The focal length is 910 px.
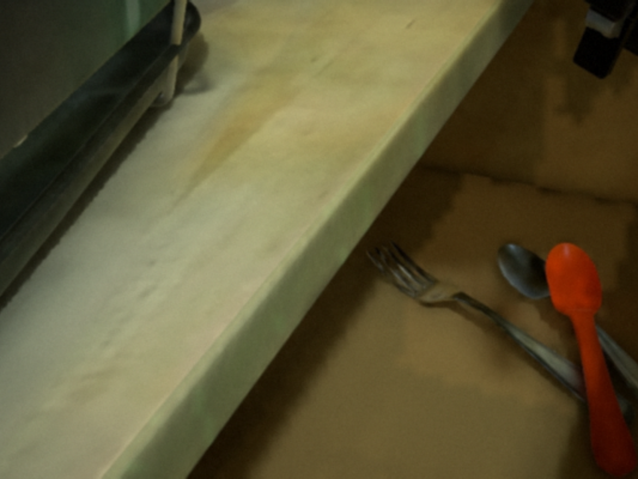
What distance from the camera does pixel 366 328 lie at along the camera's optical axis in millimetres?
575

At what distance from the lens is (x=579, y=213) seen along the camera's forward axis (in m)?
0.672

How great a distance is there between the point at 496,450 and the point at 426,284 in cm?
14.8

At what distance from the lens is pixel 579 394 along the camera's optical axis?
0.510 meters

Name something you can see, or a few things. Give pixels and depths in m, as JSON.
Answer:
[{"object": "metal fork", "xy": [542, 353], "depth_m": 0.533}, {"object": "orange spoon", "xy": [608, 425], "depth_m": 0.486}, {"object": "teaspoon", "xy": [512, 260], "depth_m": 0.618}]

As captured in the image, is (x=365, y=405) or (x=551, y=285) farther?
(x=551, y=285)

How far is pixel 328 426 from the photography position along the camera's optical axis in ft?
1.664

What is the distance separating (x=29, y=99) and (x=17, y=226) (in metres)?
0.040

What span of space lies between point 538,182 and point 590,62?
22.1 centimetres

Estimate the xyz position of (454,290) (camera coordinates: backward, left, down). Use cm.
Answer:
(-58.6, -8.7, 3.3)

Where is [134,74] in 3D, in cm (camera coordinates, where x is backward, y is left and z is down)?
(-33.3, 6.7, -6.0)

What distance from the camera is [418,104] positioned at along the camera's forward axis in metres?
0.335

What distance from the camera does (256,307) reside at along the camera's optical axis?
24.2 cm

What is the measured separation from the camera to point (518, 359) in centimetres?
54.5

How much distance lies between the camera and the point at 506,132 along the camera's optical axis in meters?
0.692

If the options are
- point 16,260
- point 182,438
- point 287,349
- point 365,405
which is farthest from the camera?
point 287,349

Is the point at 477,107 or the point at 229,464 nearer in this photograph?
the point at 229,464

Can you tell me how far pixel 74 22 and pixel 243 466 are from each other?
0.316 m
